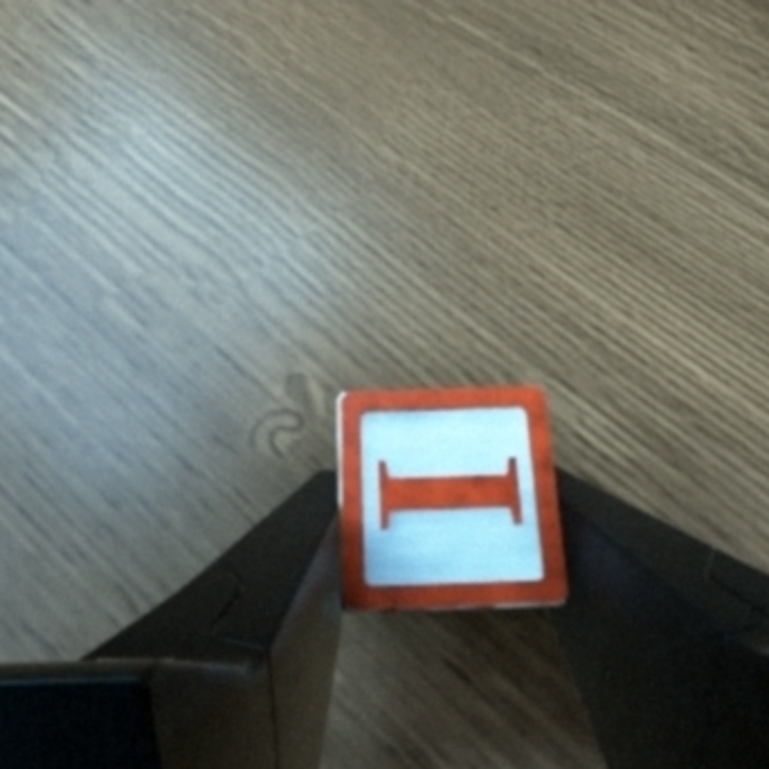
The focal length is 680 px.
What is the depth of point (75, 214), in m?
0.15
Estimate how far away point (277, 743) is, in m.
0.06
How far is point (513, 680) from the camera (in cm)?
12.1
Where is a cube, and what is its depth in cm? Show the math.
Position in the image: (432, 502)
Edges: (446, 389), (453, 609)
Span in the image = √((453 - 446)² + (609 - 389)²) = 220 px
Physical span ≈ 2.9 cm
Depth = focal length · physical span / span in the image = 680 · 2.9 / 220 = 9.0 cm
